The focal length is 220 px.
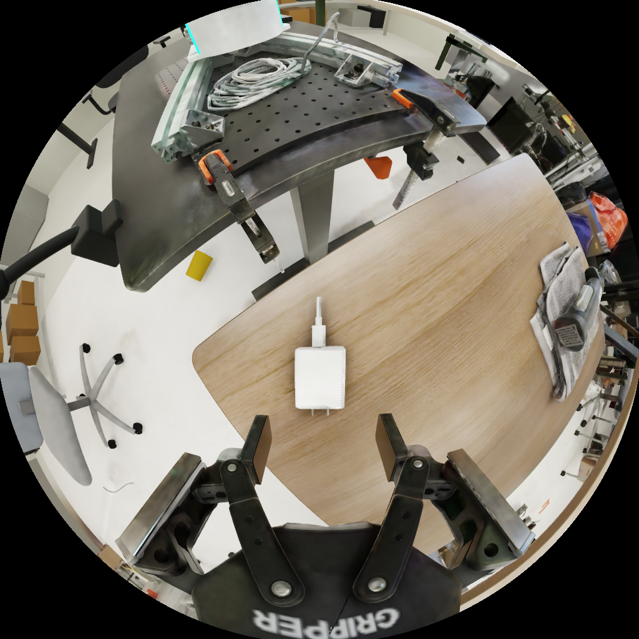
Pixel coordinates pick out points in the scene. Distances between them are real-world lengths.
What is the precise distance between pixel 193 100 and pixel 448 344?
0.427 metres

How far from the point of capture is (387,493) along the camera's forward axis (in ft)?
0.606

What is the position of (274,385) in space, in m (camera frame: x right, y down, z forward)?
(-0.040, 0.059, 0.189)

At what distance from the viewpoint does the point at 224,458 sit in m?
0.086

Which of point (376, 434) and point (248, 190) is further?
point (248, 190)

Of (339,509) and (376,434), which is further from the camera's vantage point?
(339,509)

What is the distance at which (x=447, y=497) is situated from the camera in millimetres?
69

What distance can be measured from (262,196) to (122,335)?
126.3 cm

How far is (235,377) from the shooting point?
18.9cm

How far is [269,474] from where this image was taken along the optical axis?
87.4 cm

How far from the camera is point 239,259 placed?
0.909 meters

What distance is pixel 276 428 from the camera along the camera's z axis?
0.187 metres

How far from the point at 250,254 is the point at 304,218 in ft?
1.749

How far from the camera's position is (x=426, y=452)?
0.087 metres

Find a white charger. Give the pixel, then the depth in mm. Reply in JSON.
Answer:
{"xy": [326, 384], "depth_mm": 166}

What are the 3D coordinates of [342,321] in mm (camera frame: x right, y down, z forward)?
(20, 1, 191)

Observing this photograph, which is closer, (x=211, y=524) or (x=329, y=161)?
(x=329, y=161)

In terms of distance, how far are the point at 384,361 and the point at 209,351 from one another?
0.160m
